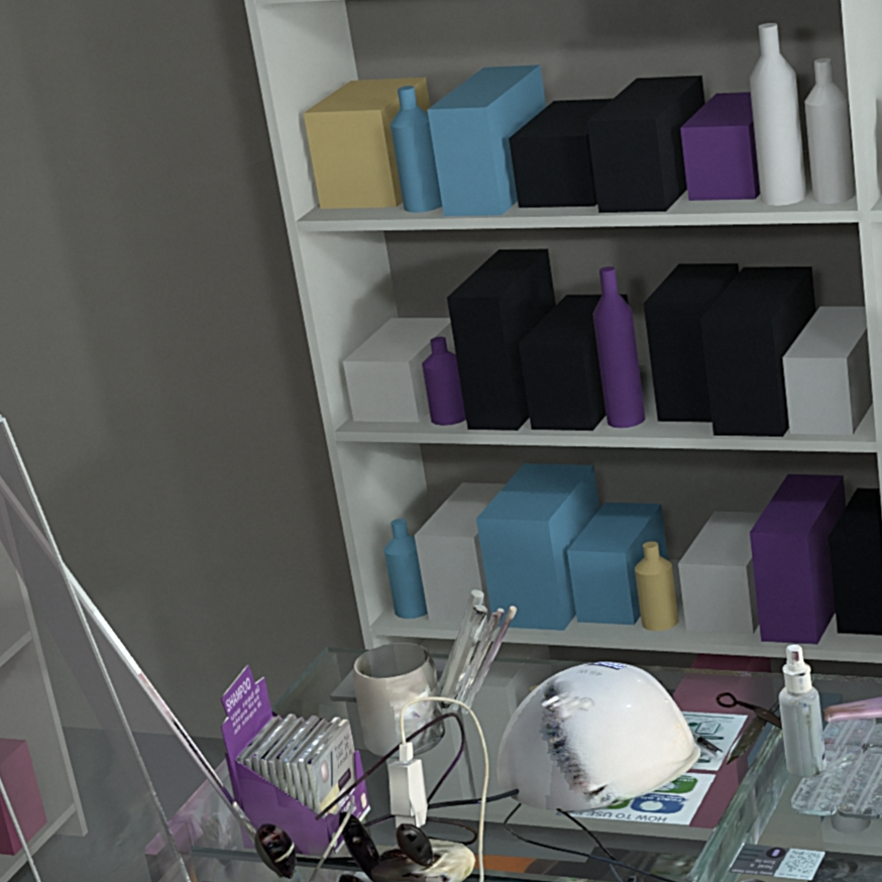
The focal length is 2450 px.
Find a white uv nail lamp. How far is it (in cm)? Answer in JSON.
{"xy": [581, 744], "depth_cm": 264.4}
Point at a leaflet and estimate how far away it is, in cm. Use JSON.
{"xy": [686, 788], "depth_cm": 266.0}
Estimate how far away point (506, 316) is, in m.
4.162
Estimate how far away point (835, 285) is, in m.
4.215
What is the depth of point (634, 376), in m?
4.143
